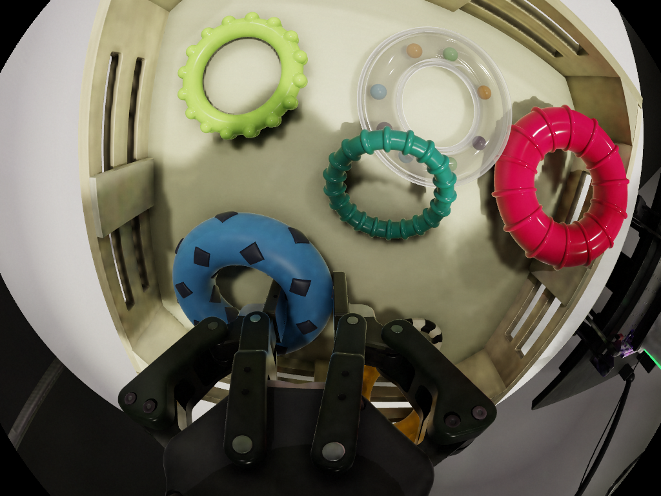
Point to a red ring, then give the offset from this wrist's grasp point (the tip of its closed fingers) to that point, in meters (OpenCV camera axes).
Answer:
(607, 199), offset (0.162, -0.048, -0.071)

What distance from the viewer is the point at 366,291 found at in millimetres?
164

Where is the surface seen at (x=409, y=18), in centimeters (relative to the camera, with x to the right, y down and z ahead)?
(4.1, -11.8, 9.1)

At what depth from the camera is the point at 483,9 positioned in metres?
0.076

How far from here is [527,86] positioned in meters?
0.103

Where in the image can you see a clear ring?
[414, 47]

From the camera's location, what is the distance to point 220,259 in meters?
0.115

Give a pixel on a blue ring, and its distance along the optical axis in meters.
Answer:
[201, 255], 0.113 meters

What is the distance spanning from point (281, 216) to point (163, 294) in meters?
0.114

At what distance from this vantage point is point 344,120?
118 mm

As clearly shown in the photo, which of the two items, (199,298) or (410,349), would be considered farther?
(199,298)

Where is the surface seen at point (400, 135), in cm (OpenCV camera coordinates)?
(2.7, -4.3, 9.1)

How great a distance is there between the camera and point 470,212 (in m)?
0.140

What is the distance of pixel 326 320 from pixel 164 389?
0.298 feet

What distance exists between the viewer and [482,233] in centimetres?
14.7

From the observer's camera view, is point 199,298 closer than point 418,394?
No

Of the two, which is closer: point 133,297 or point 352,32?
point 352,32

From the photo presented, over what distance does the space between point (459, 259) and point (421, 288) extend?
1.26 inches

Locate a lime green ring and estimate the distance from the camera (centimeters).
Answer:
[289,68], 9.6 centimeters

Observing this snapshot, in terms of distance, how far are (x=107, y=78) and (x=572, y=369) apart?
669mm

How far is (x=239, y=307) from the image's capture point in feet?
0.554
